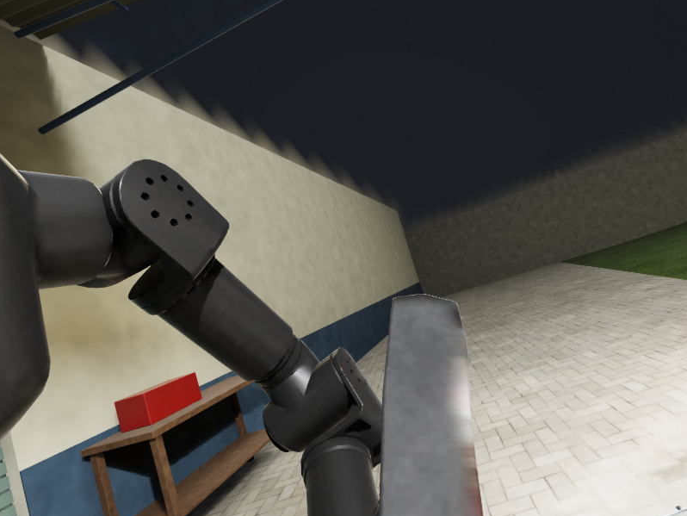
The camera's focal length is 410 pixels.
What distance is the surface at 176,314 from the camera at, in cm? 46 centimeters
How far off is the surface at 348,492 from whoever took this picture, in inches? 16 inches
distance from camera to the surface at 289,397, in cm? 52 centimeters
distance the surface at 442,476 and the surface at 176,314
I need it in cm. 40 centimeters
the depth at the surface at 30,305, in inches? 13 inches
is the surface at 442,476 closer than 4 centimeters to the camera No
